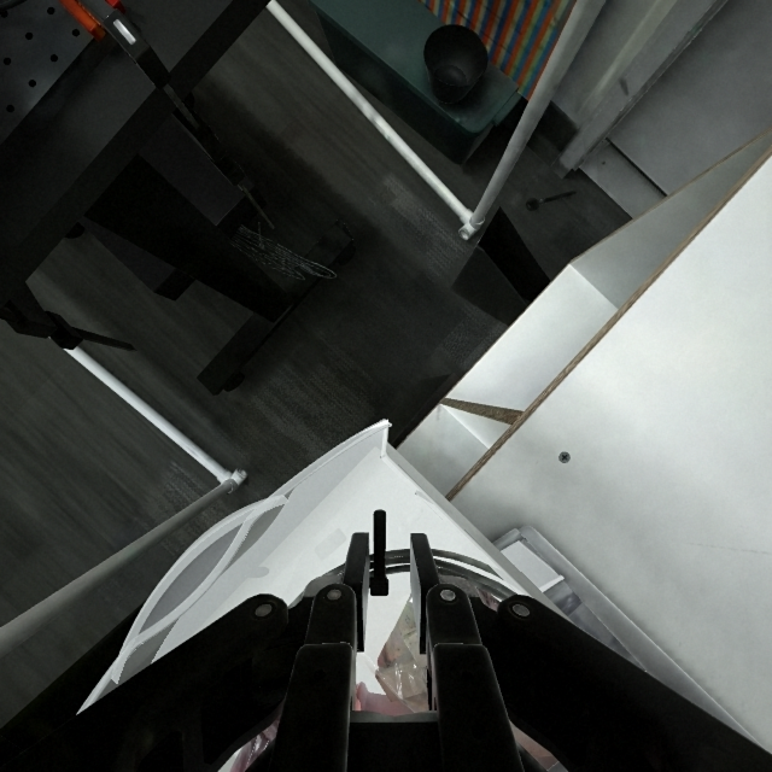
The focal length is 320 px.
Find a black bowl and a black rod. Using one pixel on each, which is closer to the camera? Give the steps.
Black bowl: at (454, 62), depth: about 83.2 cm
Black rod: at (379, 583), depth: about 13.8 cm
Compare the depths: 13.8 < 83.2
Closer to the camera: black rod
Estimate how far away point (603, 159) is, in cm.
101.9
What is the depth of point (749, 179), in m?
0.207
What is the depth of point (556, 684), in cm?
8.3
